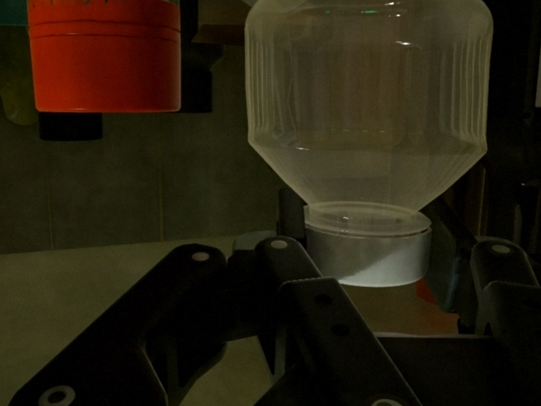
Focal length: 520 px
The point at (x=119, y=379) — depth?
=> Around 0.081 m.
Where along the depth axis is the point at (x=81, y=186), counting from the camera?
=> Around 0.383 m.
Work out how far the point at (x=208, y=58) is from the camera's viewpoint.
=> Around 0.308 m.
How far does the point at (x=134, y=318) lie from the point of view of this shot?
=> Around 0.095 m.
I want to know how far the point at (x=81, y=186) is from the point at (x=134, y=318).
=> Around 0.312 m.
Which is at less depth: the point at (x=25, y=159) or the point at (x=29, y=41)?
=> The point at (x=29, y=41).
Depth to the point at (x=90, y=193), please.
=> Around 0.386 m.
